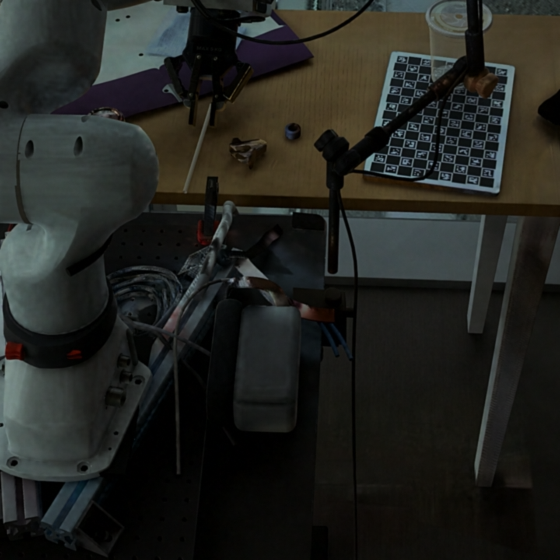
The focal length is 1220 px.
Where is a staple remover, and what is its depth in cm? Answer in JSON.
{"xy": [258, 150], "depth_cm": 179.5}
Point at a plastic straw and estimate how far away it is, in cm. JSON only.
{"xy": [200, 144], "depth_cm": 182.9}
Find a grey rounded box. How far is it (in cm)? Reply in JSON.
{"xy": [272, 378], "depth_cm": 143.4}
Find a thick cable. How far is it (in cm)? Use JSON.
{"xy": [227, 210], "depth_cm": 169.3}
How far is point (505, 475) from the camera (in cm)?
229.3
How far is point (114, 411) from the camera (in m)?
1.418
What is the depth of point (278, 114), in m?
1.880
